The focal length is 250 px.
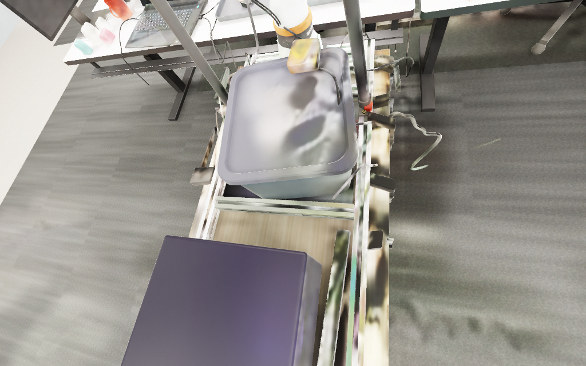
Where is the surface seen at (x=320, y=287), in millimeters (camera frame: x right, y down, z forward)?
(73, 274, 658)

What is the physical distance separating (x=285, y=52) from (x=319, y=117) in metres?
0.346

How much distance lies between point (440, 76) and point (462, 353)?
1.474 metres

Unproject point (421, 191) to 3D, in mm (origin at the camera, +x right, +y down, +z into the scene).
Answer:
(681, 44, 1328)

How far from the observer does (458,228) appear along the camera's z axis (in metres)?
1.219

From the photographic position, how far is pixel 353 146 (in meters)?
0.547

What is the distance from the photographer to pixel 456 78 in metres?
1.514

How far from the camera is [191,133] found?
1925 millimetres

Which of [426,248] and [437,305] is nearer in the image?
[437,305]

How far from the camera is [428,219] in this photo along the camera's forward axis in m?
1.269

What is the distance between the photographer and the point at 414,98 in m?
1.541

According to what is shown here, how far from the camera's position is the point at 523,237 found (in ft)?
3.734

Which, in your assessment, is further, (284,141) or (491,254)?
(491,254)

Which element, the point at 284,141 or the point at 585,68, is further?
the point at 585,68

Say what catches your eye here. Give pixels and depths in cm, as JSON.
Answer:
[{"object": "small yellowish-brown box", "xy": [303, 51], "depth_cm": 66.0}]

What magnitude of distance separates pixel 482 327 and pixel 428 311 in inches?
7.99

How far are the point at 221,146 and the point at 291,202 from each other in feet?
0.822

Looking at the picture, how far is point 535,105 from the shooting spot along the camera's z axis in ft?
4.385
